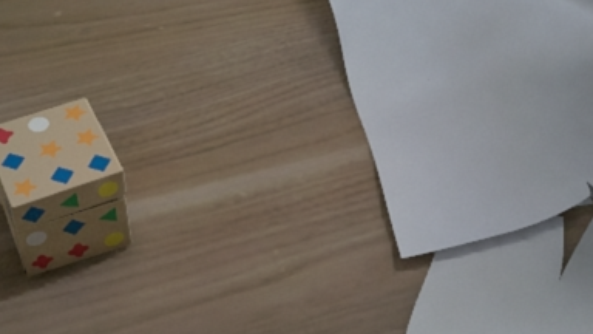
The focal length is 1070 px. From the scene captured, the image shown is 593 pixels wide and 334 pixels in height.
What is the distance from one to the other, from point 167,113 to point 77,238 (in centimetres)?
11.2

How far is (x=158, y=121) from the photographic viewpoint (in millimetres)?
598

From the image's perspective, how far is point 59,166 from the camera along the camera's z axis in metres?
0.500

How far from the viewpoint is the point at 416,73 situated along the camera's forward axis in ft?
2.041

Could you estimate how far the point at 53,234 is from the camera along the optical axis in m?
0.508

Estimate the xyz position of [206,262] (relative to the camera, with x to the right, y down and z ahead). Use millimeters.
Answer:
(-45, 48, 533)

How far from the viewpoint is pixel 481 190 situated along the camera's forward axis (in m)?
0.561

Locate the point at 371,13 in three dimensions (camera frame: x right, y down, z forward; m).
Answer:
(0.045, -0.092, 0.646)

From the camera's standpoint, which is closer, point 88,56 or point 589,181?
point 589,181

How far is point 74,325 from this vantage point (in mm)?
505

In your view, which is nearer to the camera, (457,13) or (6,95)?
(6,95)

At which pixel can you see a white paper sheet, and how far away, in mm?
(524,54), 622 mm

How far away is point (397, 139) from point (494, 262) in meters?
0.094

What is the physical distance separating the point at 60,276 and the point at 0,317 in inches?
1.41

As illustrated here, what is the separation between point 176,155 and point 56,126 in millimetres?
83

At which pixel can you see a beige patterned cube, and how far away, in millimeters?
[60, 224], 506 millimeters

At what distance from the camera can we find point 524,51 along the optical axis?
62.3cm

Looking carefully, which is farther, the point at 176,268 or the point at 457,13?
the point at 457,13

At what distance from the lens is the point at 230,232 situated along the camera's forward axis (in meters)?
0.546
